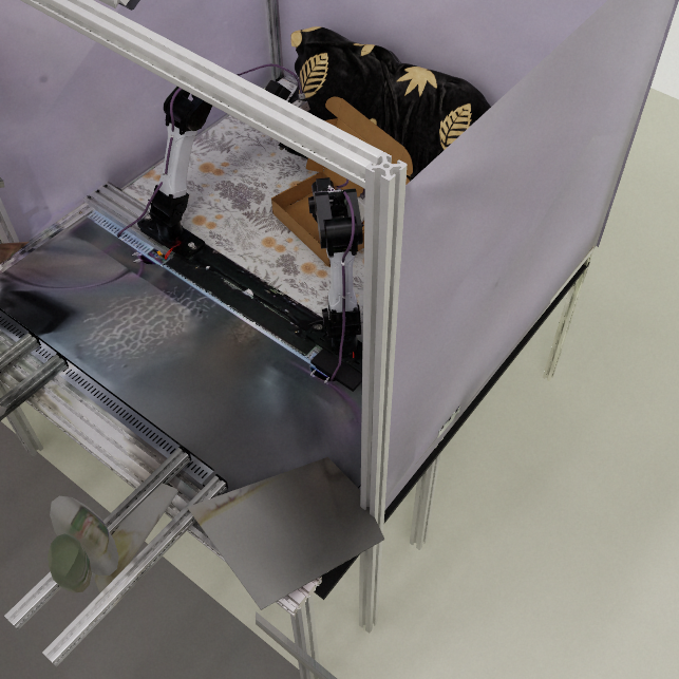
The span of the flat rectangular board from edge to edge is 31 cm.
